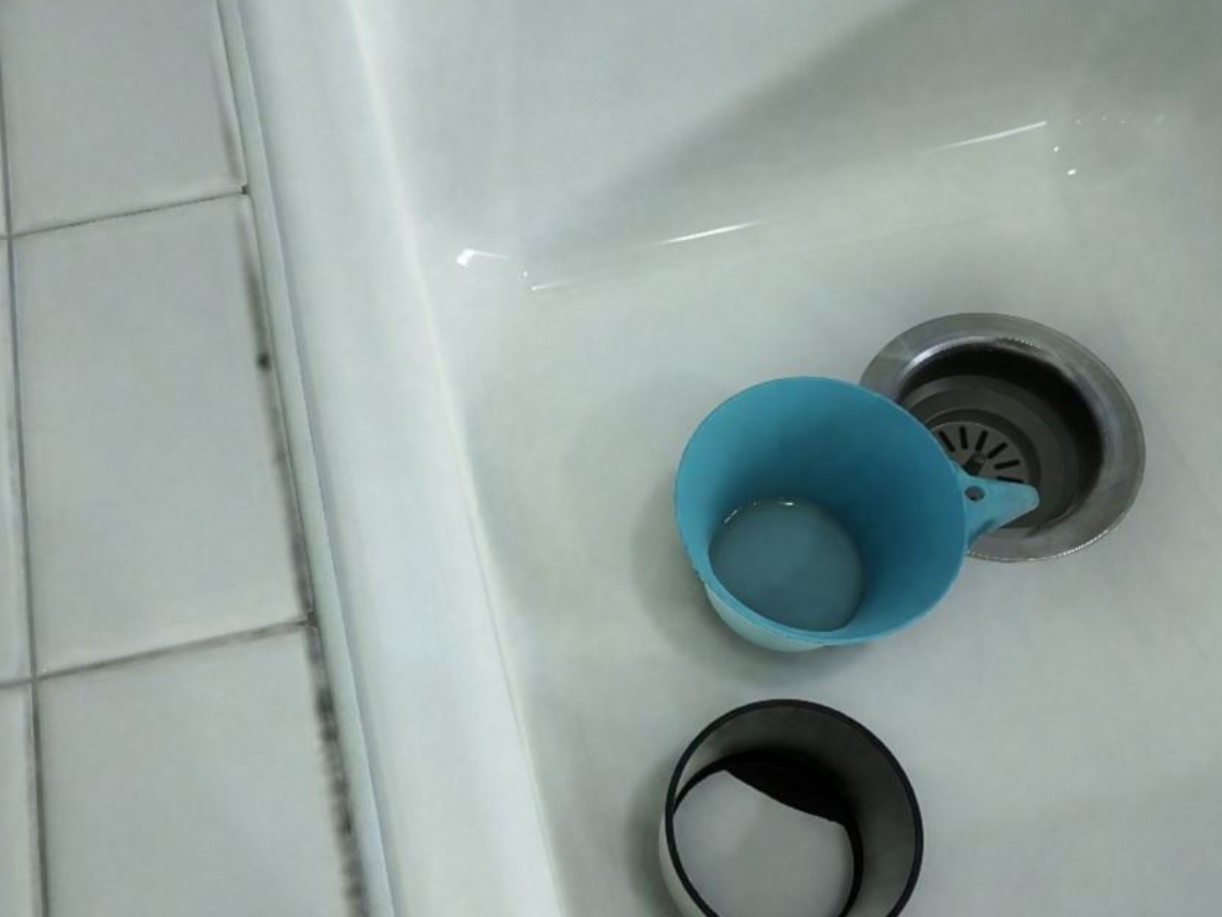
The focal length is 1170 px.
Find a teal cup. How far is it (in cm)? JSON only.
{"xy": [854, 521], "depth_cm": 44.2}
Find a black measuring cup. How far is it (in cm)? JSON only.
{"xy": [822, 774], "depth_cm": 41.2}
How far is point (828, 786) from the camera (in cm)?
41.3
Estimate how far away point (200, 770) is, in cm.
22.3
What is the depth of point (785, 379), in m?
0.41
